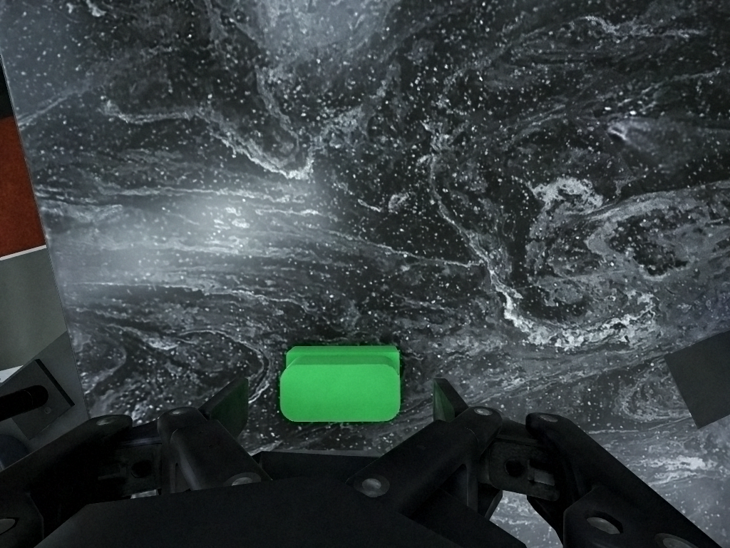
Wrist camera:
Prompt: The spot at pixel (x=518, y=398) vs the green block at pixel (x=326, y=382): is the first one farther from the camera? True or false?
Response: true

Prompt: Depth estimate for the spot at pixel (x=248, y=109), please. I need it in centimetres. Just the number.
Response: 19.9

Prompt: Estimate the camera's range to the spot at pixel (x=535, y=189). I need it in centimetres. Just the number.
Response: 19.8

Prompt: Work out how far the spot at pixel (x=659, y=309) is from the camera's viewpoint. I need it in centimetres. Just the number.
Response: 19.6

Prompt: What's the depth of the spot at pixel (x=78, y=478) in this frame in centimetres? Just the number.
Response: 9.4

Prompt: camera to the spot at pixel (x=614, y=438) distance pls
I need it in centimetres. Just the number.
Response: 19.4

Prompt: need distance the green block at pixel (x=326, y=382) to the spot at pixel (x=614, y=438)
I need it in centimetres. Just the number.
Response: 18.2

